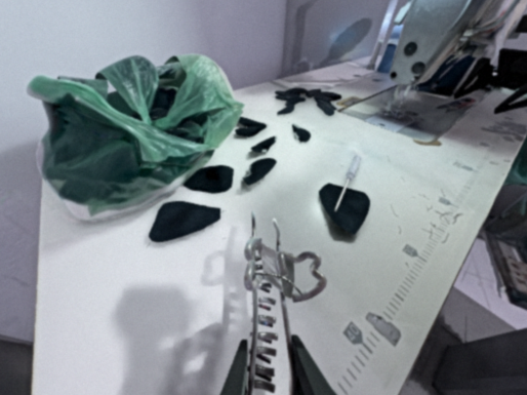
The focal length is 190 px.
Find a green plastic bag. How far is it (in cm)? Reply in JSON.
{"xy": [94, 142], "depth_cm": 19.1}
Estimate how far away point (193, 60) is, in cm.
28.0
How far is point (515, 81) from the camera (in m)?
0.390
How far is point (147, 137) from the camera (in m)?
0.187
